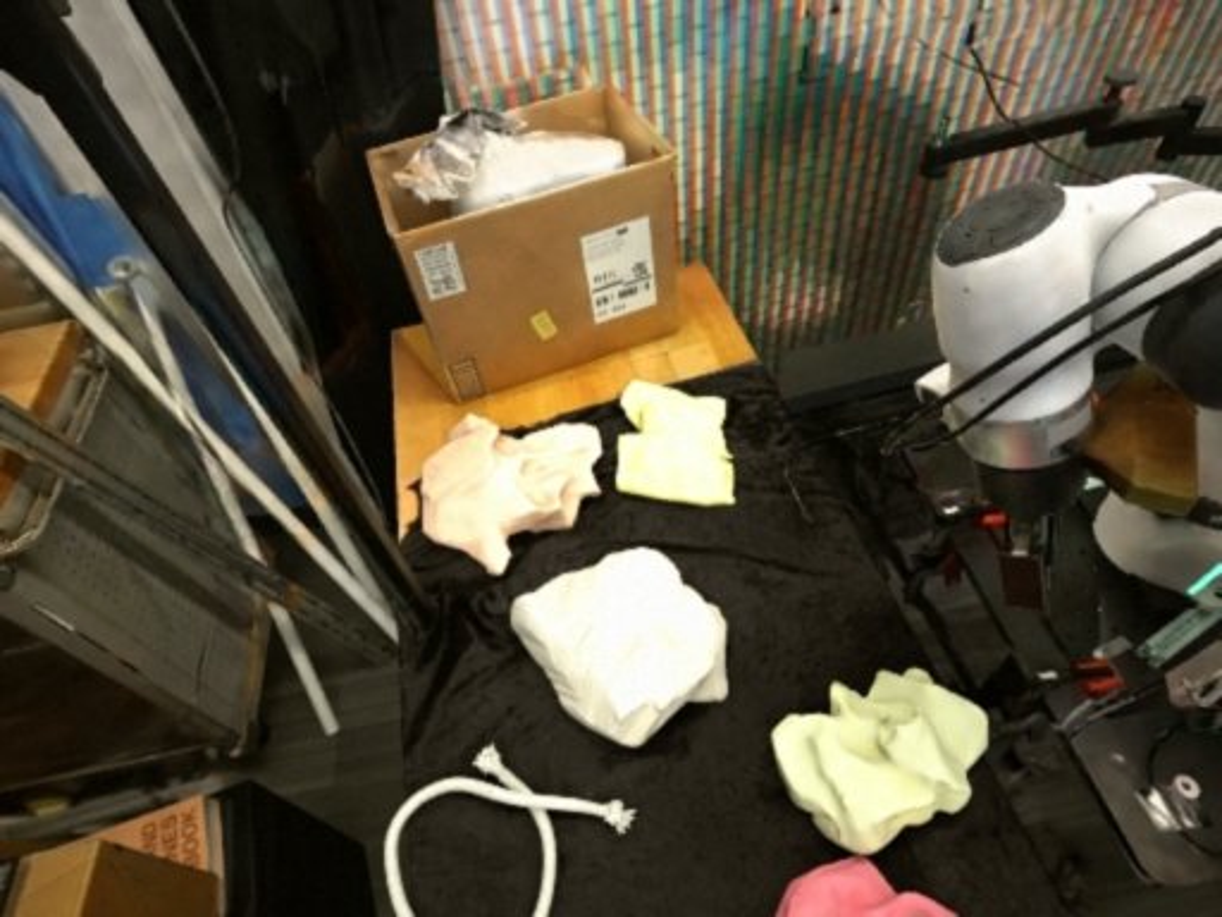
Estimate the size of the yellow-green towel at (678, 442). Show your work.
Actual size ≈ 15.0 cm
Opposite edges: (618, 439), (725, 446)
Apparent size = √((725 − 618)² + (446 − 439)²) = 107 px
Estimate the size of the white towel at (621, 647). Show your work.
Actual size ≈ 19.7 cm
Opposite edges: (552, 685), (706, 601)
Apparent size = √((706 − 552)² + (685 − 601)²) = 175 px
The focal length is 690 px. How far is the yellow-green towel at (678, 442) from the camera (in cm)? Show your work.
Distance = focal length × actual size / apparent size = 690 × 15.0 / 107 = 96.7 cm
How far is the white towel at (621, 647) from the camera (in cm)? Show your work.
Distance = focal length × actual size / apparent size = 690 × 19.7 / 175 = 77.7 cm
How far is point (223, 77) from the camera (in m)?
1.023
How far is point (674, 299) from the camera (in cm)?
110.9
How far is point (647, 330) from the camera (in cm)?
113.6
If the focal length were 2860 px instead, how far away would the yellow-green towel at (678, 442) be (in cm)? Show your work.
Distance = focal length × actual size / apparent size = 2860 × 15.0 / 107 = 400.9 cm
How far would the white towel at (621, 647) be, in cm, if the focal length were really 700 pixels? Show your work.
Distance = focal length × actual size / apparent size = 700 × 19.7 / 175 = 78.8 cm
